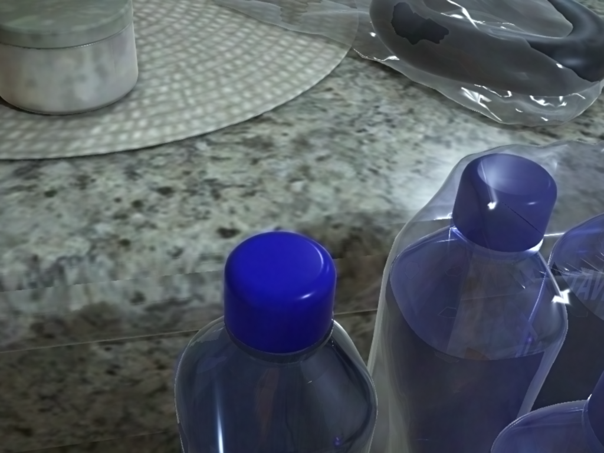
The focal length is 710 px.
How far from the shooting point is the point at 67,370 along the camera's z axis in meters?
0.313

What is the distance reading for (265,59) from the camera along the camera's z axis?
16.09 inches

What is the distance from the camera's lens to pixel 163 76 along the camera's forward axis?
0.387 meters

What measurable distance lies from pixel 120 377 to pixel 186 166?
0.100 m

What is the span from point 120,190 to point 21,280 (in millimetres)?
61

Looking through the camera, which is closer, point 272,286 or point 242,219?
point 272,286

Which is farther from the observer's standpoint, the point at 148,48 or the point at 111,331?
the point at 148,48

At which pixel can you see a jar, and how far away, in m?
(95, 66), 0.340 m

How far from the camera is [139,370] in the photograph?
32.3cm

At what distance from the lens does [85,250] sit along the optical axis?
0.279 m

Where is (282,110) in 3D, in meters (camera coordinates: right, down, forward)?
(-0.010, -0.060, 0.370)

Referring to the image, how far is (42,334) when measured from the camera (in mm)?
278

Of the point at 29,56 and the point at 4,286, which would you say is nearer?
the point at 4,286

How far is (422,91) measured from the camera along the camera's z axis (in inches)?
15.52

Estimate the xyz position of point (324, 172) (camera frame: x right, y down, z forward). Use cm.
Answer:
(1.0, -2.5, 32.9)

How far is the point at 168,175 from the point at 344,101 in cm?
11.1

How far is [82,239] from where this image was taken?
28.4cm
